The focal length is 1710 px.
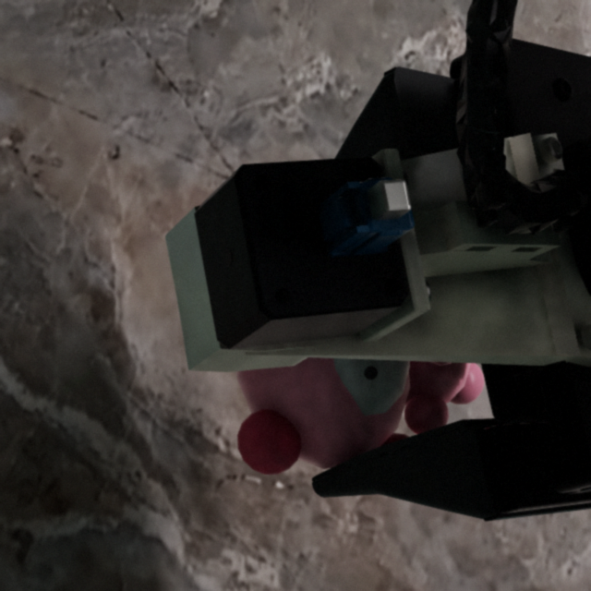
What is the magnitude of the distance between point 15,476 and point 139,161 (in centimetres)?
10.7

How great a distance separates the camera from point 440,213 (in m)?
0.333

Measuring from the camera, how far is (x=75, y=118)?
0.531 metres

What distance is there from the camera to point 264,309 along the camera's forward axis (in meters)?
0.310

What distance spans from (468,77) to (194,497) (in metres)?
0.205

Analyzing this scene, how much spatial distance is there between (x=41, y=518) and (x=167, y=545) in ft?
0.125

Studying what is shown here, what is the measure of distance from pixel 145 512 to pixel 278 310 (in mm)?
207

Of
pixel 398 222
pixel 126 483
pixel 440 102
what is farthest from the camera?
pixel 126 483

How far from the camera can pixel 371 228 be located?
1.004 ft

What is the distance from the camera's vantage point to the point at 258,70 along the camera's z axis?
1.817 ft

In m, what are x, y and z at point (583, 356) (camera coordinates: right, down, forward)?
(0.061, 0.013, 0.361)

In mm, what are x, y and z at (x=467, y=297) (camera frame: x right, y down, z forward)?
(36, 0, 354)

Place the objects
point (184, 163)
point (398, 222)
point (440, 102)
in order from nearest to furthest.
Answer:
1. point (398, 222)
2. point (440, 102)
3. point (184, 163)

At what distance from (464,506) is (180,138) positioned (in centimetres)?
19.9

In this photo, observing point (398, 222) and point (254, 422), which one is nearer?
point (398, 222)

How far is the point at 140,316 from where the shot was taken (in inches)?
20.47

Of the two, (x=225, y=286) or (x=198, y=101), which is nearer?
(x=225, y=286)

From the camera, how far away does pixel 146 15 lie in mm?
547

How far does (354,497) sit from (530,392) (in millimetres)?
154

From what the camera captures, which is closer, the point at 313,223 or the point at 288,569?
the point at 313,223

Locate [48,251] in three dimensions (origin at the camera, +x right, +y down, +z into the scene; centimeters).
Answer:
(-7.5, -1.3, 51.7)

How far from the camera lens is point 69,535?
49.6 centimetres

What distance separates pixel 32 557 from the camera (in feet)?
1.611
